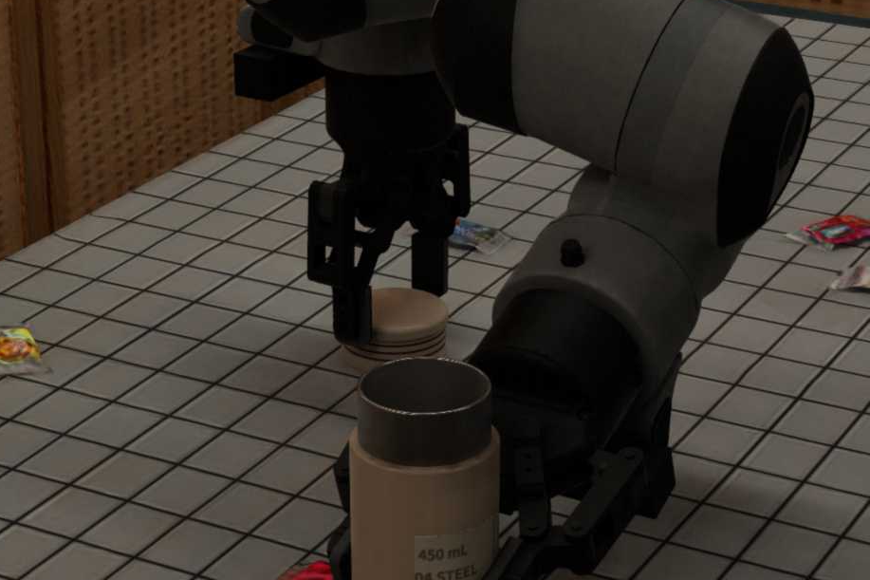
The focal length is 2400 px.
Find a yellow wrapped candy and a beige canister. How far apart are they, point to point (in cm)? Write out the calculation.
Yellow wrapped candy: at (4, 360), depth ≈ 141.8 cm
Beige canister: at (435, 442), depth ≈ 98.7 cm
Offset in the image plane ≈ 24.7 cm
Depth offset = 141.8 − 98.7 = 43.1 cm
Straight-line distance = √(offset in the image plane² + depth offset²) = √(24.7² + 43.1²) = 49.7 cm
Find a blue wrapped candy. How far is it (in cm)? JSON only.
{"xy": [490, 241], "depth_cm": 158.9}
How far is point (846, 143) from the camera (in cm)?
176.7
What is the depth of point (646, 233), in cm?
113.7
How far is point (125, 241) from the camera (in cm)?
160.3
